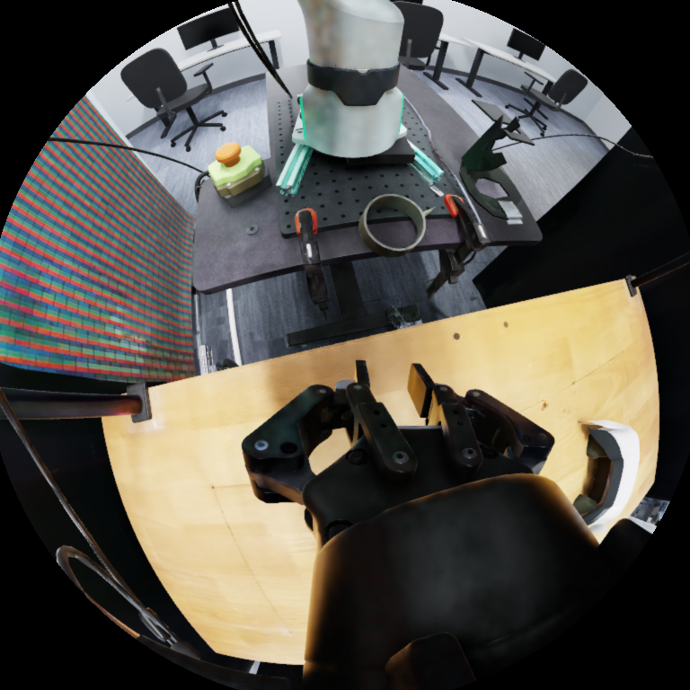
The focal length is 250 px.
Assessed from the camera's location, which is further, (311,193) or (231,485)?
(311,193)

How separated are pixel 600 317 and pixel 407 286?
959 mm

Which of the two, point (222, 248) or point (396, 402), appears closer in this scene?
point (396, 402)

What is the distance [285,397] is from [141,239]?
0.963 m

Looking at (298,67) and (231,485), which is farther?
(298,67)

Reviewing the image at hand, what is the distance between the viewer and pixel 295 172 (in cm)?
29.8

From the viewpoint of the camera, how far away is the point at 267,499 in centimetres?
8.0

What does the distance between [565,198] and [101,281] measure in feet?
4.749

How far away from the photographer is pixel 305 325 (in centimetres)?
116.7

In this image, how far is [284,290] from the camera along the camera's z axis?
3.929ft

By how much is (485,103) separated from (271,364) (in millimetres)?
515

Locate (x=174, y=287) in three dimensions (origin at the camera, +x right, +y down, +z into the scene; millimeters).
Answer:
(-758, -254, 909)

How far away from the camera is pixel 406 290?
119.4cm

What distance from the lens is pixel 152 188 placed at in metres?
0.720

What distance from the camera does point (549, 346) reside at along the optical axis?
10.90 inches

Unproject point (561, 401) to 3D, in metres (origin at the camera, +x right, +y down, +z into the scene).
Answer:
(0.319, 0.083, 0.263)

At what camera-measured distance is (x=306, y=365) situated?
27.5 cm
